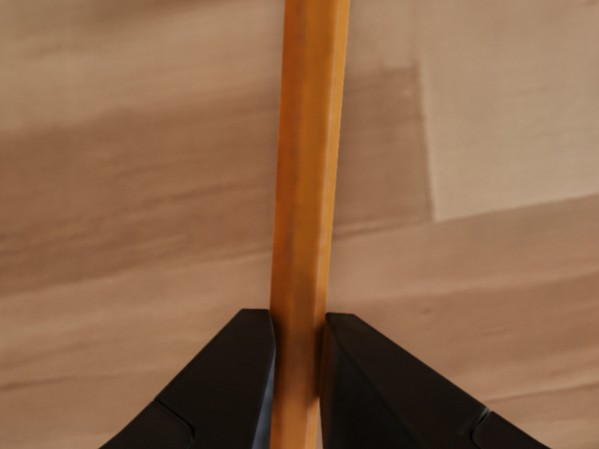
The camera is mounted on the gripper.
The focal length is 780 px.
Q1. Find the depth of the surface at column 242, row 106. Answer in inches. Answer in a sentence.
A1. The surface at column 242, row 106 is at a depth of 5.7 inches.

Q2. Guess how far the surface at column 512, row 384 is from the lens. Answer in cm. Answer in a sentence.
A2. The depth of the surface at column 512, row 384 is 17.3 centimeters.

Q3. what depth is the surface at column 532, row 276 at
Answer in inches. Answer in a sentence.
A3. The surface at column 532, row 276 has a depth from the camera of 6.4 inches.

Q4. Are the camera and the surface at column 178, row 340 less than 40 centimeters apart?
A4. yes

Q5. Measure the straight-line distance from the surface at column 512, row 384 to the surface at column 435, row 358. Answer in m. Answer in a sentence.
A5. In the real scene, the surface at column 512, row 384 and the surface at column 435, row 358 are separated by 0.019 meters, point to point.

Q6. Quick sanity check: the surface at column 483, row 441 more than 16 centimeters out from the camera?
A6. no

